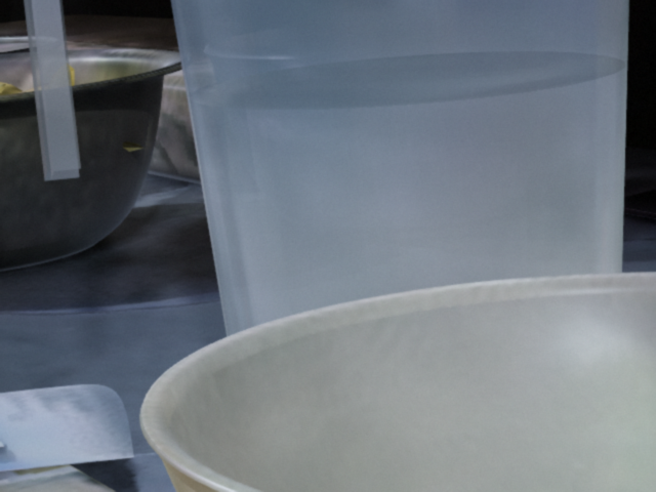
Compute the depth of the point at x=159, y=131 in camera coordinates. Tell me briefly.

It's about 1.070 m away.

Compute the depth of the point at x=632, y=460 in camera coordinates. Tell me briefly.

It's about 0.453 m away.

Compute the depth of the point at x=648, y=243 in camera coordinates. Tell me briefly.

It's about 0.795 m away.

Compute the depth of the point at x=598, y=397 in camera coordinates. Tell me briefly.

It's about 0.466 m away.

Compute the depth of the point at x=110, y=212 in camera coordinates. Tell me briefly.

It's about 0.859 m away.

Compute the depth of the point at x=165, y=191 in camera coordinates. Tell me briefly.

It's about 1.040 m away.

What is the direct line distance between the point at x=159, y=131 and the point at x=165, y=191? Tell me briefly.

About 0.048 m.

